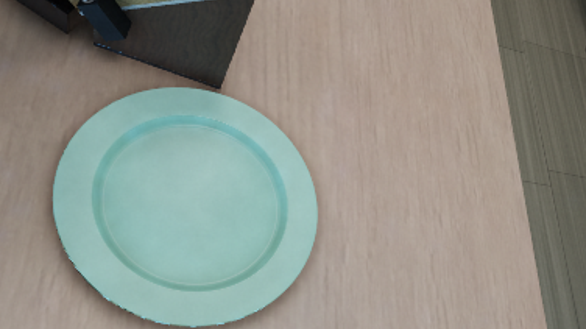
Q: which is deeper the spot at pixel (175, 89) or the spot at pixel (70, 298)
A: The spot at pixel (175, 89).
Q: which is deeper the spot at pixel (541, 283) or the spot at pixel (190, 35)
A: The spot at pixel (541, 283).
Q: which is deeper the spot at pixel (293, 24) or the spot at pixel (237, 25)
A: The spot at pixel (293, 24).
